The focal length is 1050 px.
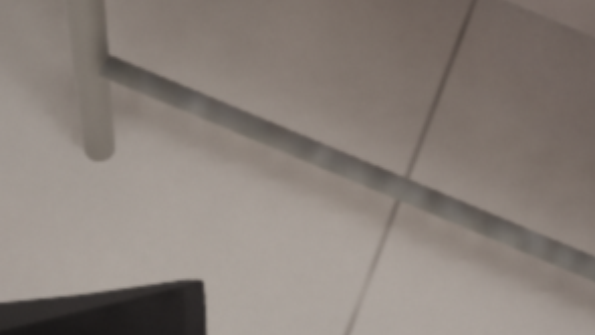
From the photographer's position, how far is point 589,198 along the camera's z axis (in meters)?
1.360

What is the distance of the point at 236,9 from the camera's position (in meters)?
1.406

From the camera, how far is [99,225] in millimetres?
1261

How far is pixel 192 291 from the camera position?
11.9cm

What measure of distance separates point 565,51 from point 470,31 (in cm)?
13.7

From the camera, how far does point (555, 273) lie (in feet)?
4.301

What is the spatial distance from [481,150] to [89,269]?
1.708 feet

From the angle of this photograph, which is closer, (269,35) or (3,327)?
(3,327)

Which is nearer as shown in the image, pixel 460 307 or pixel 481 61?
pixel 460 307

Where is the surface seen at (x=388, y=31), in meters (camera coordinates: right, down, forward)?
(0.124, -0.186, 1.423)

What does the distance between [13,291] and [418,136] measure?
0.538 m

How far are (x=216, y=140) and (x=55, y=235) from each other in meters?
0.229

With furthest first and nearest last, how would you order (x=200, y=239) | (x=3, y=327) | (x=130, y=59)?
(x=130, y=59) > (x=200, y=239) > (x=3, y=327)

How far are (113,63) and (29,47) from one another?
11.80 inches

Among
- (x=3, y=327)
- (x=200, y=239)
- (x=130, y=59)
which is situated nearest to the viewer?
(x=3, y=327)

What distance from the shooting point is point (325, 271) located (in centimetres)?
127.3

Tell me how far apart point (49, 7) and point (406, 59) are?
47.4 cm

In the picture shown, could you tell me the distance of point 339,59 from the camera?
1395mm

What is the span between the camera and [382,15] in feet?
4.699

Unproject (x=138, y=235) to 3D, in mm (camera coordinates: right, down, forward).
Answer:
(-190, 81, 1262)

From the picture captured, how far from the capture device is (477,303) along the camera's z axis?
128.1cm

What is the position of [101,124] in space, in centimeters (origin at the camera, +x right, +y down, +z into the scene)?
(-22.2, -4.9, 120.2)
